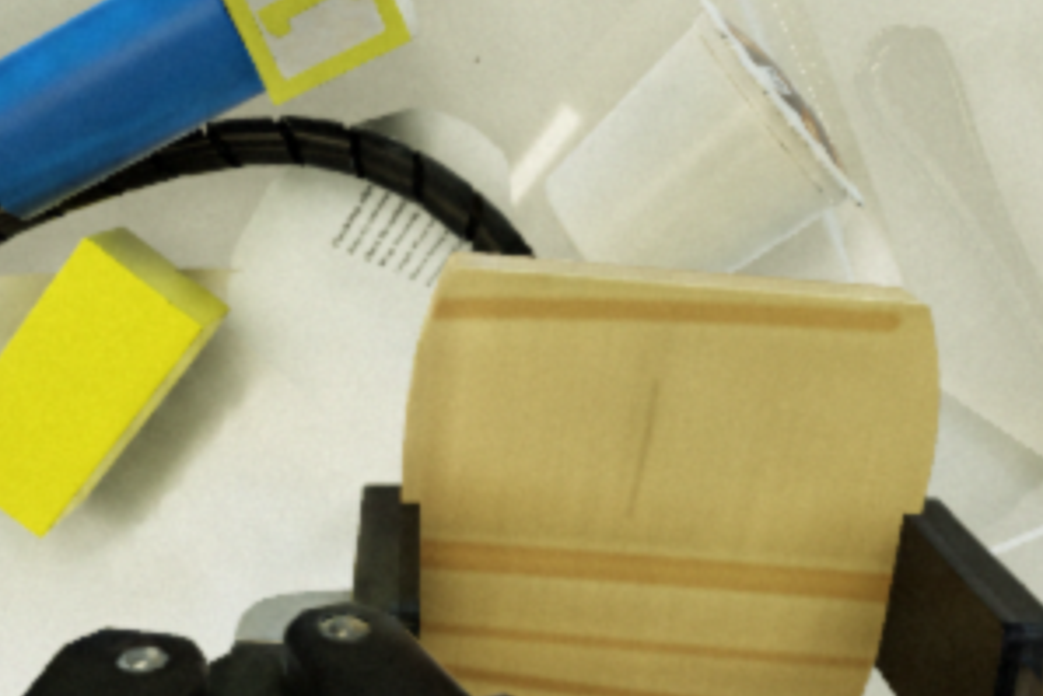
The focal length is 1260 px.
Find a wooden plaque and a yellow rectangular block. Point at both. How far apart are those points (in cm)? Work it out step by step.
Wooden plaque: at (719, 582), depth: about 15.9 cm
Yellow rectangular block: at (96, 323), depth: about 26.0 cm
Offset in the image plane: about 11.5 cm
Depth offset = 26.0 - 15.9 = 10.1 cm
Straight-line distance = sqrt(offset in the image plane^2 + depth offset^2) = sqrt(11.5^2 + 10.1^2) = 15.3 cm
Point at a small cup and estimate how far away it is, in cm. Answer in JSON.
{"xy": [708, 141], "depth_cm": 22.7}
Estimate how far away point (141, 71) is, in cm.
23.8
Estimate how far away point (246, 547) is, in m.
0.299
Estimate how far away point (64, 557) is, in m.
0.304
